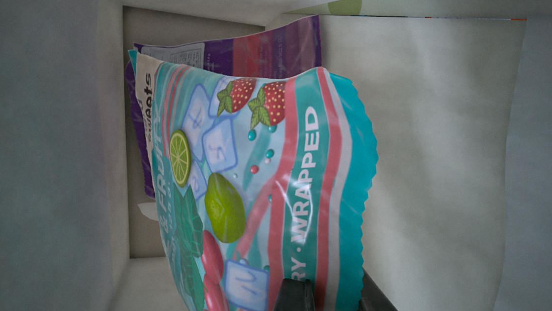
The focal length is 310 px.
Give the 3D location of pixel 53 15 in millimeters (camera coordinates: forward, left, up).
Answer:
(139, 95, 60)

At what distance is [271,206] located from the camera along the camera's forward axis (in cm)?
7.9

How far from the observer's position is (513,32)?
0.09 metres

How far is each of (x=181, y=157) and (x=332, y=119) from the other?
0.201ft

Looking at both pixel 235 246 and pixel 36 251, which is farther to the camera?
pixel 36 251

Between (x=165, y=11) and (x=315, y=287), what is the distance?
243 millimetres

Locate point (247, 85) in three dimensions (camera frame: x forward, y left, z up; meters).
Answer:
(0.083, 0.007, 0.018)

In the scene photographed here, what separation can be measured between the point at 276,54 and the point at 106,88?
12.0cm

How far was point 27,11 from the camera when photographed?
11.8 cm

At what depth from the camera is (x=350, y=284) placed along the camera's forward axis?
6.9 centimetres

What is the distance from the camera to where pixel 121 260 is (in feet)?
0.82

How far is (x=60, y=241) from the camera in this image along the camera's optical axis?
0.14 meters

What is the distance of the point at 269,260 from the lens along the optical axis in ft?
0.27

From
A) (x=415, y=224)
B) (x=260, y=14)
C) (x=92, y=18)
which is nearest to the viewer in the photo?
(x=415, y=224)

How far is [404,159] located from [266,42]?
0.347ft

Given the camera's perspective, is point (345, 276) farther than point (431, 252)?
No

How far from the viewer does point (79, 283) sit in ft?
0.54
